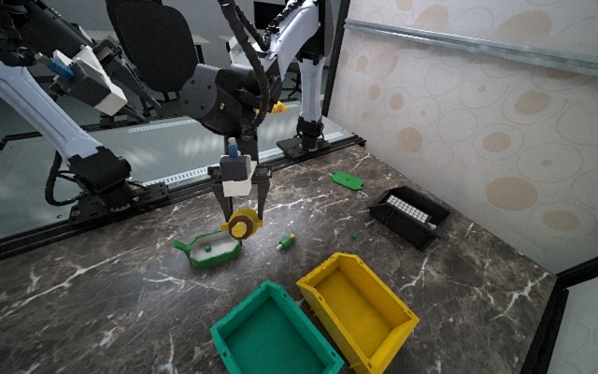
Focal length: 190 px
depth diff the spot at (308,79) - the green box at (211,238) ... 7.2 cm
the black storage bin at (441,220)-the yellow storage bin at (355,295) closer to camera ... The yellow storage bin
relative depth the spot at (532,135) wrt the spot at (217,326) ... 17.7 cm
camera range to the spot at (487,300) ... 42.8 cm
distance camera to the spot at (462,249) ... 52.2 cm
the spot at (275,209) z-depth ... 55.9 cm
